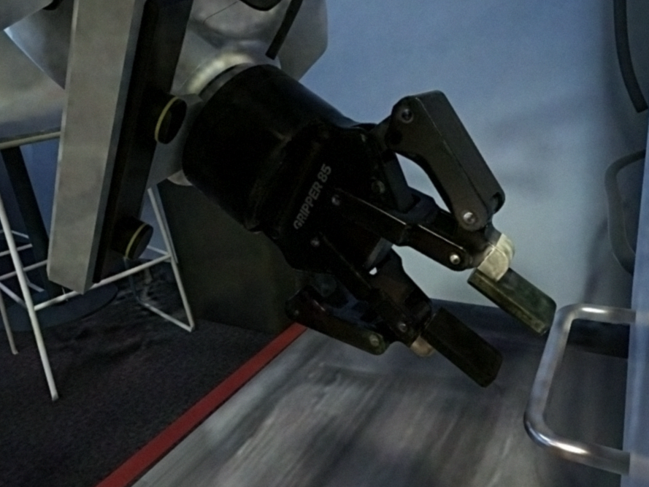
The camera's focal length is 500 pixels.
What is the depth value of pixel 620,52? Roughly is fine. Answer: Approximately 97cm.
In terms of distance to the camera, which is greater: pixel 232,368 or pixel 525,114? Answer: Pixel 232,368, by depth.
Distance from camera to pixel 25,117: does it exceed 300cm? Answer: no
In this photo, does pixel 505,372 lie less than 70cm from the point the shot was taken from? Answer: no
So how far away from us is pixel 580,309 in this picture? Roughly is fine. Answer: It's roughly 25cm from the lens.
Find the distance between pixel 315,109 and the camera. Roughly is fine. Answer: It's about 22cm away.
